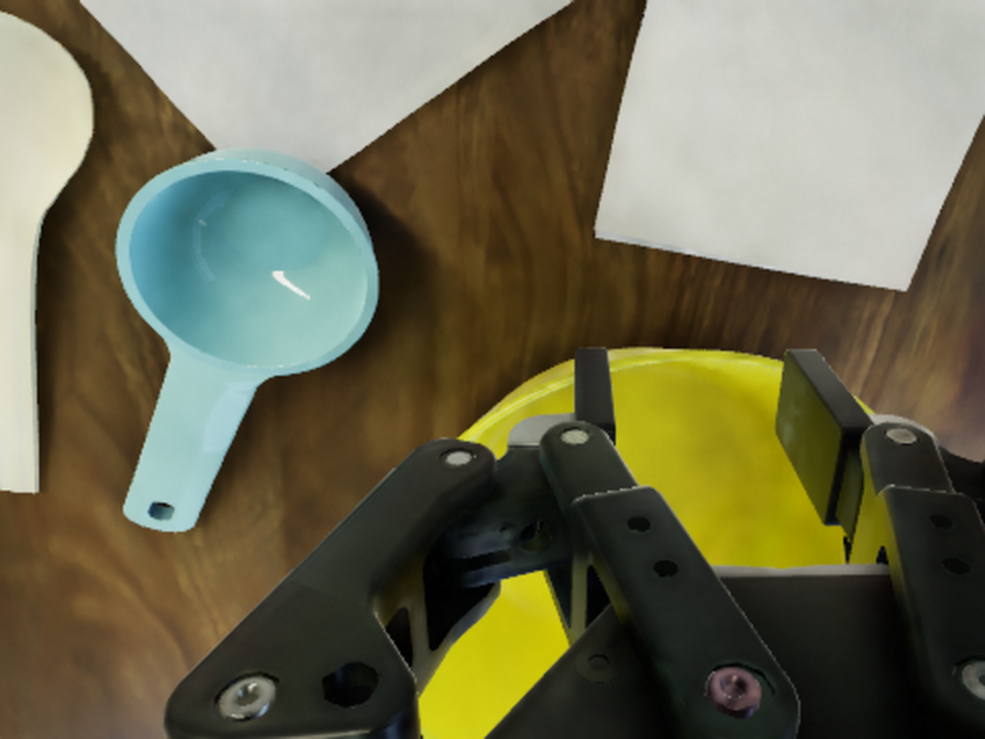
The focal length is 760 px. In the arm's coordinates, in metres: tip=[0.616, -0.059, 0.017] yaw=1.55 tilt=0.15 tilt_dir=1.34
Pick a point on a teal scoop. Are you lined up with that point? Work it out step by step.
Teal scoop: at (265, 257)
Spot straight below the gripper: (610, 258)
Error right in the picture: about -0.105 m
Error up in the picture: about 0.005 m
Picture right, in the arm's axes = (cos(yaw), sin(yaw)) = (cos(1.55), sin(1.55)) = (0.021, 1.000)
Picture up, in the arm's axes = (-sin(yaw), cos(yaw)) = (-1.000, 0.021)
Move = error right * picture right + error up * picture up = -0.105 * (0.021, 1.000) + 0.005 * (-1.000, 0.021) = (-0.007, -0.105) m
New position = tip + move = (0.616, -0.059) + (-0.007, -0.105) = (0.609, -0.164) m
Distance to move = sqrt((-0.007)^2 + (-0.105)^2) = 0.105 m
Lined up (within 0.02 m)? 0.105 >= 0.02, so no
